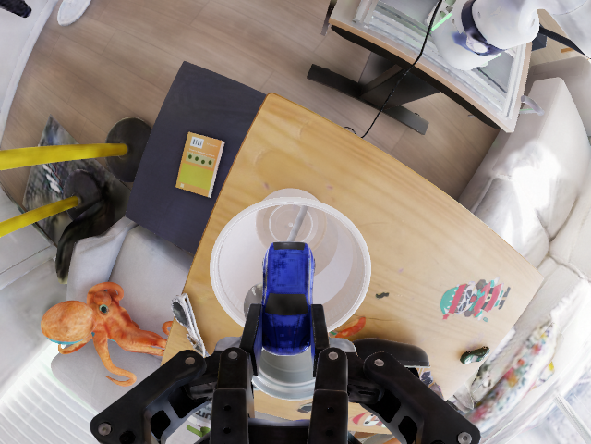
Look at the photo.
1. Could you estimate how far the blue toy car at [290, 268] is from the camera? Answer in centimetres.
14.7 centimetres
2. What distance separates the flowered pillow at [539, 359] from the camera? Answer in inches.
31.1 inches
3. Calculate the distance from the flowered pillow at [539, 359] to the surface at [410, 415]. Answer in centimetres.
154.3 centimetres
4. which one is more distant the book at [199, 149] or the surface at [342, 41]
the surface at [342, 41]
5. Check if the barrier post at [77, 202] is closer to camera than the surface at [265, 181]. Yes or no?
no
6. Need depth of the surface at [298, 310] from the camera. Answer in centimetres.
13.7 centimetres
